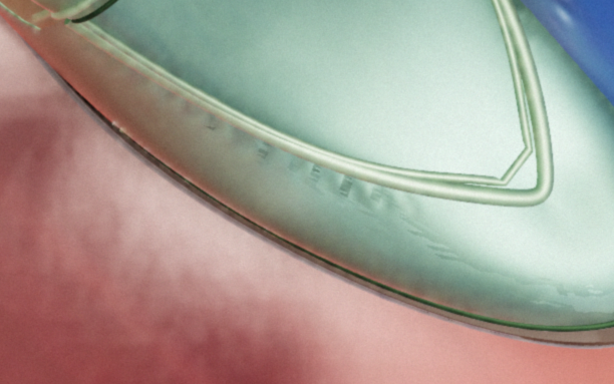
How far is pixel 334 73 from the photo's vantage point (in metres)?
0.241

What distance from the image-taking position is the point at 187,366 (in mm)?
288

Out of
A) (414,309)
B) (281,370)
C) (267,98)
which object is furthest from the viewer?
(281,370)

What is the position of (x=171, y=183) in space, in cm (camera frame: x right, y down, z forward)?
(-3.1, -0.2, 28.4)

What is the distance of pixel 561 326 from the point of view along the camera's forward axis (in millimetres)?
260

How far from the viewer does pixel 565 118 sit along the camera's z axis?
253mm

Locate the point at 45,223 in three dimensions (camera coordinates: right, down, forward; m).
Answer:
(-0.059, 0.007, 0.280)

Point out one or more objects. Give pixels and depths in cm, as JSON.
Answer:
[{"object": "green leather loafer", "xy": [313, 70], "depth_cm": 24.0}]

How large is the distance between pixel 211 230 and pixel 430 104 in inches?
2.65

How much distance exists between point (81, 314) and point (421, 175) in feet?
0.291

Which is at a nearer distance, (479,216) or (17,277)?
(479,216)

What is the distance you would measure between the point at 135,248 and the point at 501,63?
95 mm

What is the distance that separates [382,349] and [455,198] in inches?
2.44

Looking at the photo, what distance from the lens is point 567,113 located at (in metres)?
0.253

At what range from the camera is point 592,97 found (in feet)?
0.835

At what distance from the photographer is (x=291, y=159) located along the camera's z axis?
0.247m

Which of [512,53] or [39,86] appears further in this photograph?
[39,86]

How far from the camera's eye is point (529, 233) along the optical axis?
25.1 cm
